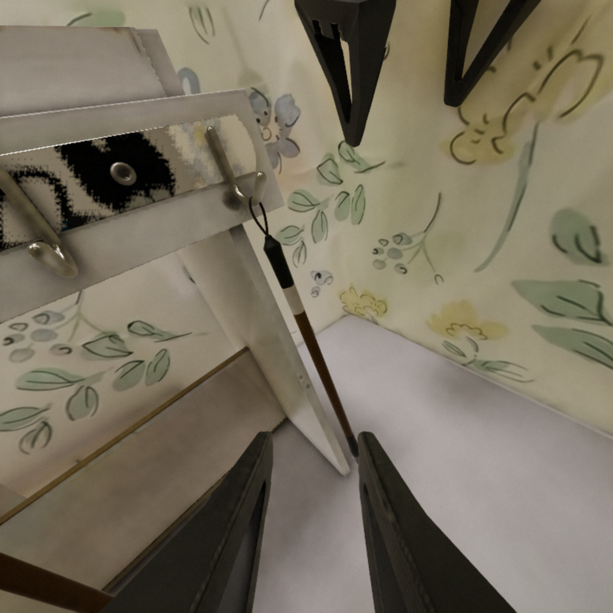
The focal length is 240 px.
depth reading for the spot at pixel (361, 428) (inches) ... 13
greater camera distance (the spot at pixel (45, 183), the spot at pixel (73, 488)) ... spot at pixel (73, 488)
the spot at pixel (96, 570) observed depth (inches) ... 10
sensor-to-spot at pixel (255, 297) distance (inches) ... 7
